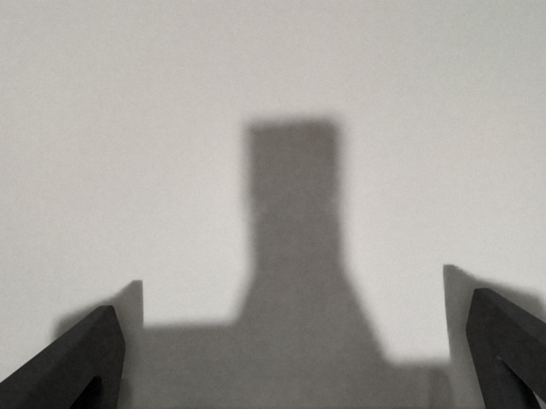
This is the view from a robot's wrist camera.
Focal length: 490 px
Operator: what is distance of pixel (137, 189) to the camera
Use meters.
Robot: 0.134
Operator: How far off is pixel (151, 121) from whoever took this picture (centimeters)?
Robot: 13.6
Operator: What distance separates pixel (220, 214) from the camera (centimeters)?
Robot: 13.3
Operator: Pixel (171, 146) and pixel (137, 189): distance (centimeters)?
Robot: 1.5
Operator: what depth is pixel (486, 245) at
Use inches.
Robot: 5.1
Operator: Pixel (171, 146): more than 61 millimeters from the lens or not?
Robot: Yes
